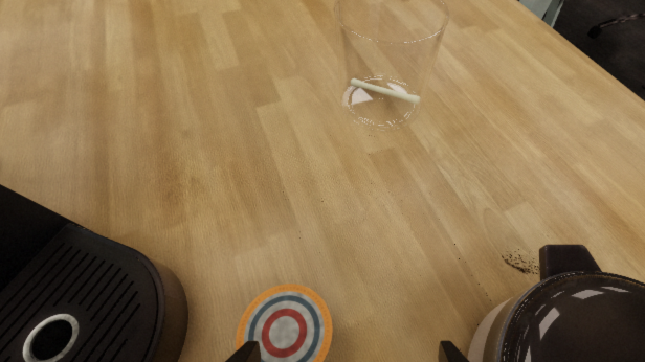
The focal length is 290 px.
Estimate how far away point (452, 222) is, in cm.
24.0
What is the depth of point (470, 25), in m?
0.384
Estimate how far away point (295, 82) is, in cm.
31.7
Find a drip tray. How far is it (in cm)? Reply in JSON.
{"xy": [162, 353], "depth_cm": 16.7}
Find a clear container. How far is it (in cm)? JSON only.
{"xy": [385, 55], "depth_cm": 21.1}
